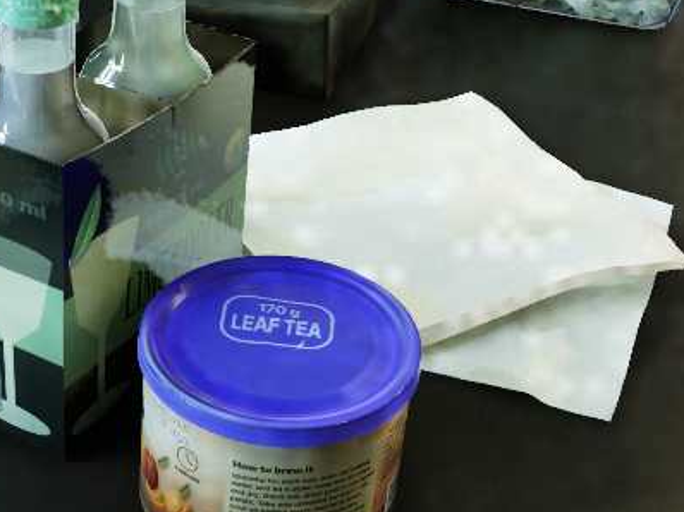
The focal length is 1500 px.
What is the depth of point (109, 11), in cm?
53.4
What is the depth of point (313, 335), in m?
0.468
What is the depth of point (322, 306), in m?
0.482
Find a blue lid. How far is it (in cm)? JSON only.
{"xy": [334, 332], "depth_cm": 47.1}
